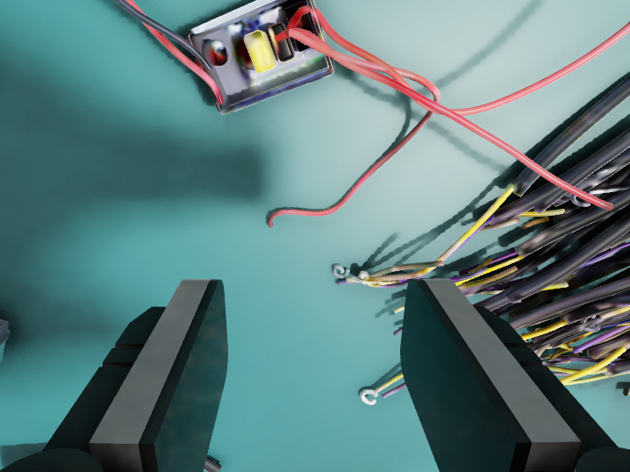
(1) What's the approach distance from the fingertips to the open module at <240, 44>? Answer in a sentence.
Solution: The open module at <240, 44> lies ahead of the gripper tips, along the gripper axis, by 0.084 metres.
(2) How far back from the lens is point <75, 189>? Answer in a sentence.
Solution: As far as I can tell, point <75, 189> is 0.156 metres from the camera.
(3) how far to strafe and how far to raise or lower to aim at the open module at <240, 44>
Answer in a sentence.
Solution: To center the open module at <240, 44> on the tool axis, the gripper moves 0.022 metres left and 0.054 metres up.
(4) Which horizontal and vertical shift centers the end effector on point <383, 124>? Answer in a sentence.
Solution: The alignment correction needed for point <383, 124> in the gripper's own frame is 0.030 metres right and 0.027 metres up.
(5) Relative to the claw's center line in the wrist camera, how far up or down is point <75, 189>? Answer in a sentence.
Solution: Aligning the fingers with point <75, 189>, as seen in the wrist camera, takes a vertical move of 0.003 metres up.
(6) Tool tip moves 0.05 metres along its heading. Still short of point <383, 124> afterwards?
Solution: Yes
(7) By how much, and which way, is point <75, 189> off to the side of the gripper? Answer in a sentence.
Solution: Lining my fingers up with point <75, 189> takes a sideways move of 0.088 metres left.
